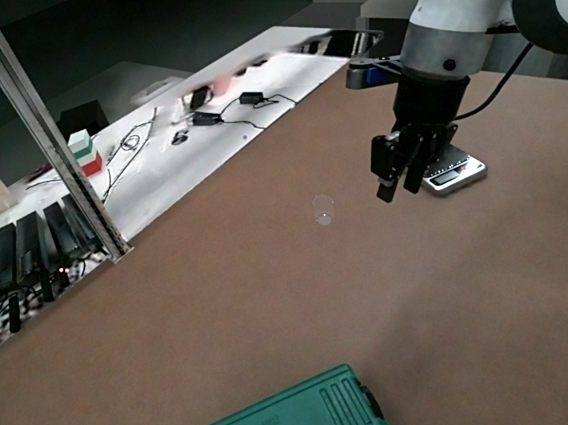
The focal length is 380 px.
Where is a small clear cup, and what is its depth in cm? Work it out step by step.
Pixel: (325, 210)
Edge pixels: (322, 194), (322, 226)
Apparent span = 226 − 194 = 32 px
Physical span ≈ 7.5 cm
Distance from the camera = focal length × physical span / apparent span = 380 × 7.5 / 32 = 89.1 cm
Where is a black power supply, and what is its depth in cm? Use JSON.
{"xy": [28, 233], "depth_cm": 106.8}
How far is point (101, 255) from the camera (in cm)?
99.1
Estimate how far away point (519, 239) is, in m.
0.750
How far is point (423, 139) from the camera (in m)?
0.482
